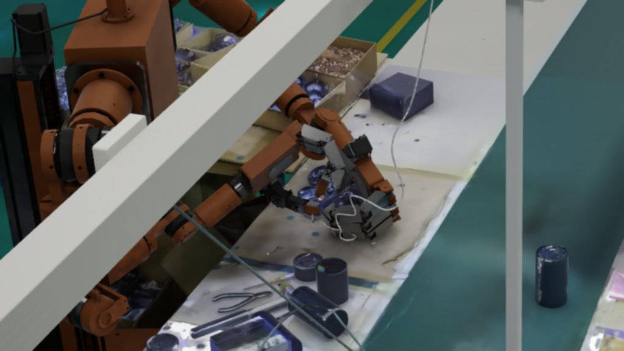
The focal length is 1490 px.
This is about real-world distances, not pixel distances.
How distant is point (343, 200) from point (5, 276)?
194.0cm

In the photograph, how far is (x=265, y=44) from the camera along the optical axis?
185.0 cm

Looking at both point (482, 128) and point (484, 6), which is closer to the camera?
point (482, 128)

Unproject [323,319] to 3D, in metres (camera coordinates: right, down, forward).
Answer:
(0.022, 0.278, 2.882)

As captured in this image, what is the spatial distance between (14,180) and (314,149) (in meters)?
0.637

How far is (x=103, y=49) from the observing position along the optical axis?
2.879 meters

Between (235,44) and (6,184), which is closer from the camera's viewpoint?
(6,184)

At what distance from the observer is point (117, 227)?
152.4cm

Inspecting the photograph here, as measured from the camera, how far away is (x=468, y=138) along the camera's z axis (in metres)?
3.606

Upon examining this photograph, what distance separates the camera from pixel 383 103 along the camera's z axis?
3730 mm

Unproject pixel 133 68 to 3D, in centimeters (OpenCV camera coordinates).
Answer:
(-34.1, -20.4, 285.1)

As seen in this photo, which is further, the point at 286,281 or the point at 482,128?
the point at 482,128

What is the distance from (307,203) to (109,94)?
0.529m

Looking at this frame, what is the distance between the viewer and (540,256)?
9.599ft

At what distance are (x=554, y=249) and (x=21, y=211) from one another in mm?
1130

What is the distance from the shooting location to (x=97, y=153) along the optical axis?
5.286 ft

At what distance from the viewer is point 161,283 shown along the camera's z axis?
13.831 ft

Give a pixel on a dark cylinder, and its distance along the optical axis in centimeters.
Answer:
(331, 272), 298.8 centimeters
